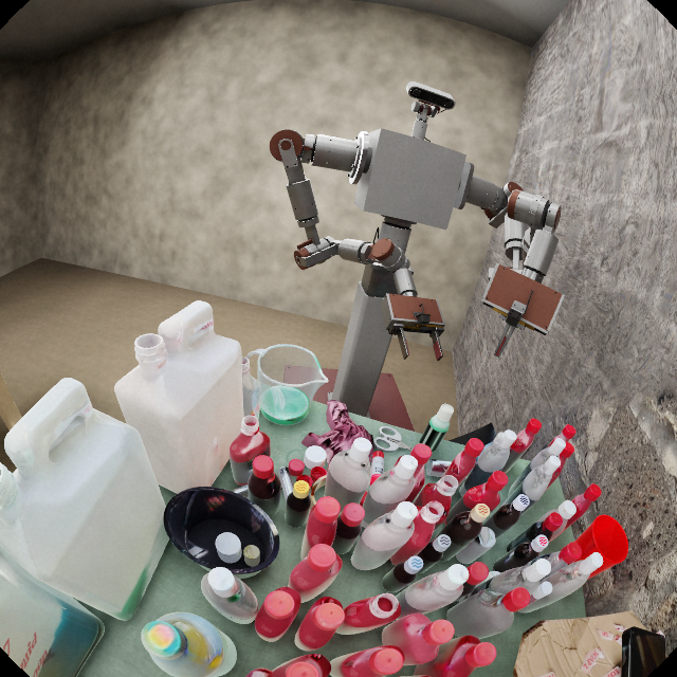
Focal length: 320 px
> depth of the point at x=593, y=336
Say it as you would aloud.
Seventy centimetres
> What's the depth of the open red bottle near x=355, y=618 in this frame? Say it as you would aloud.
Twenty-six centimetres
> From this vantage point, how far off is the point at x=388, y=547? Say it as you would aloud.
Thirty-five centimetres
